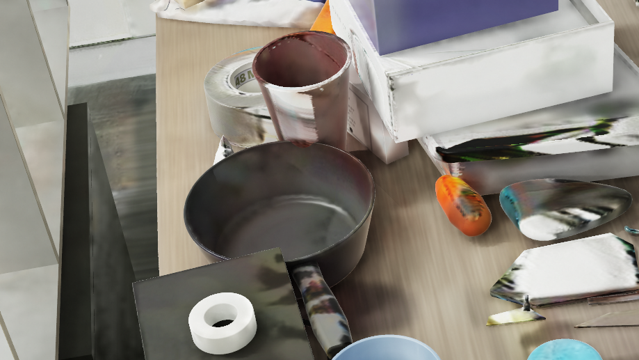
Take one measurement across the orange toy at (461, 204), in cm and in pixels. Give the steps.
True size ≈ 3.5 cm
Endpoints: (445, 214), (479, 194)
Apparent size = √((479 − 445)² + (214 − 194)²) = 39 px
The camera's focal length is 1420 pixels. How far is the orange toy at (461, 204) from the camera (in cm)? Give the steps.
Depth = focal length × true size / apparent size = 1420 × 3.5 / 39 = 127.4 cm
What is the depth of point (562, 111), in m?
1.31
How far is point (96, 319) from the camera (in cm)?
167.2
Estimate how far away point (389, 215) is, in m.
1.33
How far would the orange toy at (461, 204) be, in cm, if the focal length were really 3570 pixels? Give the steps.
Depth = focal length × true size / apparent size = 3570 × 3.5 / 39 = 320.4 cm
